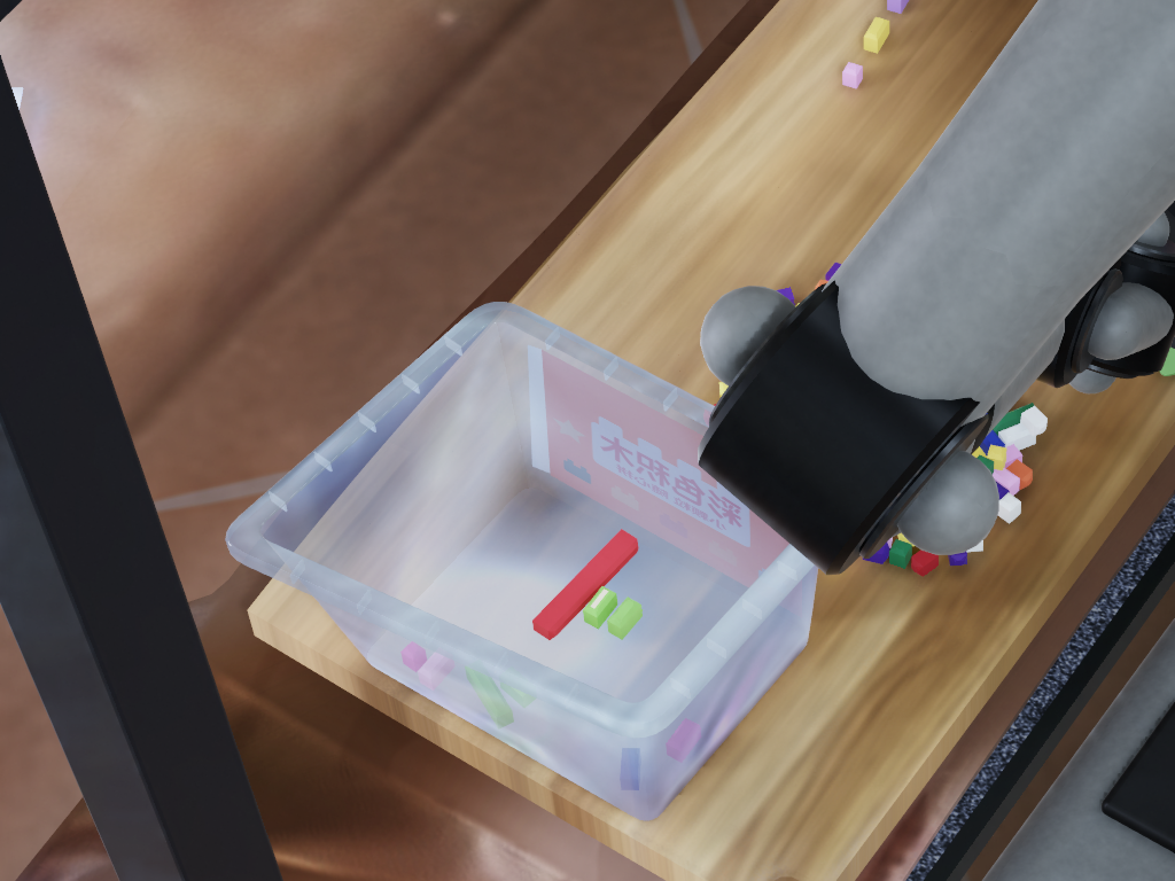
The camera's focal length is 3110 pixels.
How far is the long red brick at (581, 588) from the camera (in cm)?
154.3
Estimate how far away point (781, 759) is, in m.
1.396
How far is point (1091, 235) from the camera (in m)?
0.977
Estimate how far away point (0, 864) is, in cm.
192.7
